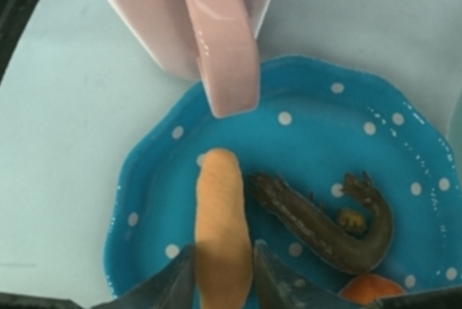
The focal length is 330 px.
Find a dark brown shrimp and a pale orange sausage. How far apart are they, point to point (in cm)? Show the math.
Dark brown shrimp: at (359, 259), depth ~ 14.9 cm
Pale orange sausage: at (225, 248), depth ~ 13.9 cm
Difference across the image ~ 6.6 cm
Depth difference = 14.9 - 13.9 = 1.0 cm
Straight-line distance = sqrt(difference across the image**2 + depth difference**2) = sqrt(6.6**2 + 1.0**2) = 6.7 cm
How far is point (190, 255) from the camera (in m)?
0.12
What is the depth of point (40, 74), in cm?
18.9
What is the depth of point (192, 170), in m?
0.17
